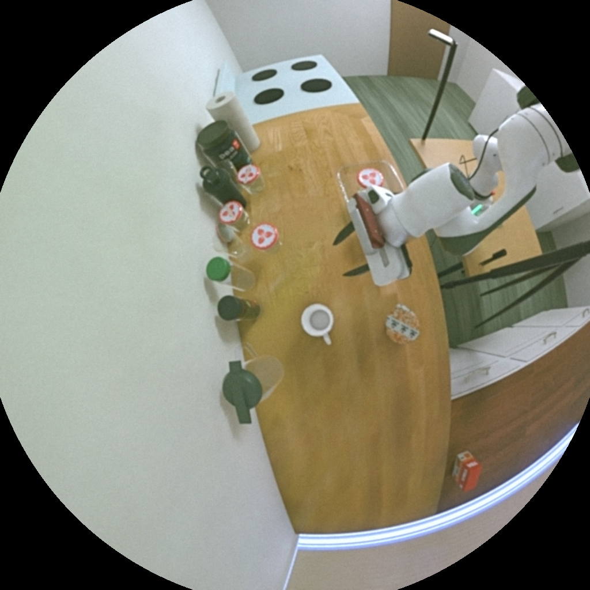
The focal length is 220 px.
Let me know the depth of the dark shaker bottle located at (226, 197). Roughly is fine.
about 24 in
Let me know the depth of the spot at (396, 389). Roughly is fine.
about 22 in
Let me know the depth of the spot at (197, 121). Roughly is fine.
about 22 in
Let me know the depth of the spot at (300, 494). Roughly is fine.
about 22 in
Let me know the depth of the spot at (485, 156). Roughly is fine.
about 15 in
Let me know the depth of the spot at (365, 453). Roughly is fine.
about 22 in
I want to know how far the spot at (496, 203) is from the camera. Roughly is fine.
about 10 in
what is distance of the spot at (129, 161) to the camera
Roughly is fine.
about 11 in
